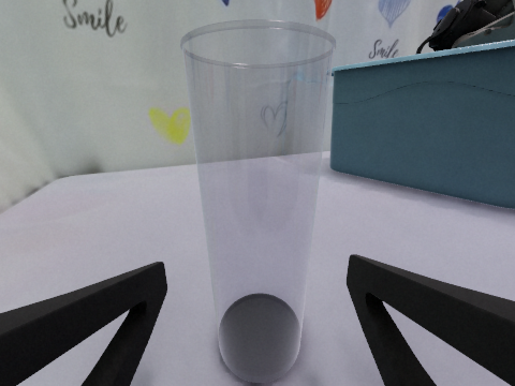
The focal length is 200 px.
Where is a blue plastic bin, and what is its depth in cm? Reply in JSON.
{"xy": [420, 134], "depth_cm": 28.9}
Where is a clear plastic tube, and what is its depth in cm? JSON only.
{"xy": [269, 73], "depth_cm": 4.6}
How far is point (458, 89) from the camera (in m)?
0.249
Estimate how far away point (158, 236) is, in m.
0.203
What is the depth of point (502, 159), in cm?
24.1
